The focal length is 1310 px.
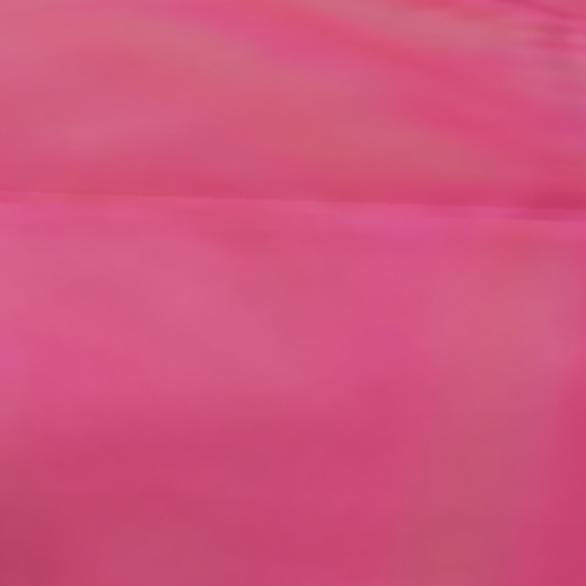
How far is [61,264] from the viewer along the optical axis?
0.10 meters

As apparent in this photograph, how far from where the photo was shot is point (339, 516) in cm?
11.2

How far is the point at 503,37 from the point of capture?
0.425 feet

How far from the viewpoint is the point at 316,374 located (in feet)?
0.34

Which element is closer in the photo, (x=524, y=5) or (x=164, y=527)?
(x=164, y=527)

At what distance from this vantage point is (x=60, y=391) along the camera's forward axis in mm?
106

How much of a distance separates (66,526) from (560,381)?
1.71 inches

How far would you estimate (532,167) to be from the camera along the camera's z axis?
0.10m

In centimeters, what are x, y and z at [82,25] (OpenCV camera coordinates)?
(-2.2, -2.7, 13.2)

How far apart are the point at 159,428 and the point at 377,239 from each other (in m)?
0.03

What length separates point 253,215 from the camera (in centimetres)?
9.8

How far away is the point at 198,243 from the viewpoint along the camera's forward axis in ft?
0.33

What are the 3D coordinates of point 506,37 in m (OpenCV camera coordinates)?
(0.021, -0.026, 0.129)

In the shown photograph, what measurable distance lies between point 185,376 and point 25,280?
15 mm

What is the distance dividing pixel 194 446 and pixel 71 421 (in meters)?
0.01

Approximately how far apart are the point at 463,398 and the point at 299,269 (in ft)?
0.06

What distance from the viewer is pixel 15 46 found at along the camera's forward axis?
12.6 centimetres

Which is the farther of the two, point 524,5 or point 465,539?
point 524,5

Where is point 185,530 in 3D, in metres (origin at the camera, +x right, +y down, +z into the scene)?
(-0.009, 0.020, 0.113)
